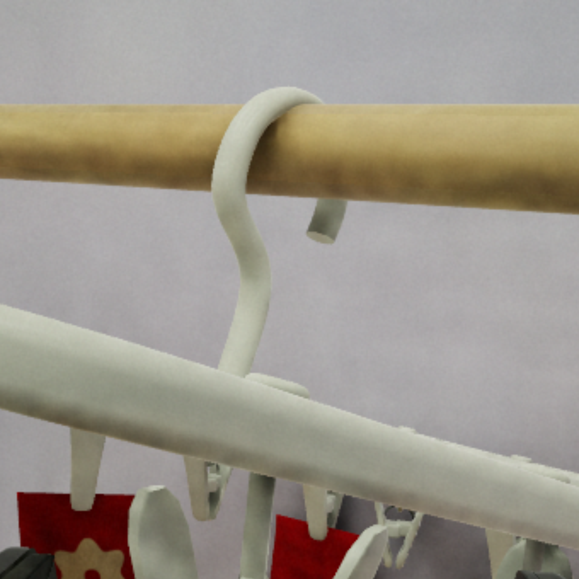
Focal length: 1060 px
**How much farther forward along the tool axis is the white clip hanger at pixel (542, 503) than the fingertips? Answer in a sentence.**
Along the tool axis, the white clip hanger at pixel (542, 503) sits beyond the tool tip by 3.5 centimeters.

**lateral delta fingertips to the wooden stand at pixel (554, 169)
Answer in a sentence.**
Laterally, the wooden stand at pixel (554, 169) lies away from the gripper tips by 6.0 centimeters right.

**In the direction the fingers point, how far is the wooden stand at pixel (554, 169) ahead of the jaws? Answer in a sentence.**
Looking down the gripper's axis, the fingertips are behind the wooden stand at pixel (554, 169) by 15.9 centimeters.

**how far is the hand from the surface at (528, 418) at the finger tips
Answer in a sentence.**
Right now, the surface at (528, 418) is 39.7 centimeters from the gripper tips.

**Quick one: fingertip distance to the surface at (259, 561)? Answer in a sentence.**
From the end effector fingertips to the surface at (259, 561) it is 1.8 centimeters.

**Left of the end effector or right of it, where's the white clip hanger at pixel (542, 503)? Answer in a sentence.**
For alignment with the white clip hanger at pixel (542, 503), the direction of travel is right.

